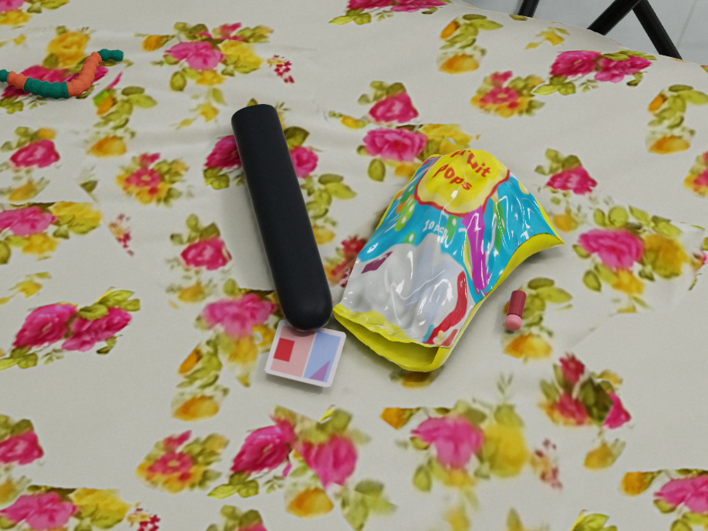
How far is the lip balm at pixel column 514, row 313 from the black cylinder at pixel column 281, row 246? -> That's roughly 20 centimetres.
How far is the spot at column 42, row 304 from the colourful candy bag at pixel column 412, row 283? -> That's roughly 31 centimetres.
How far is the spot at column 610, row 70 from the spot at column 311, row 482? -> That's roughly 52 centimetres.
How far is the spot at column 193, row 488 from the spot at column 369, row 456? -> That's roughly 14 centimetres.
How far is the spot at column 111, row 32 from the spot at column 252, row 345? -> That's roughly 39 centimetres.
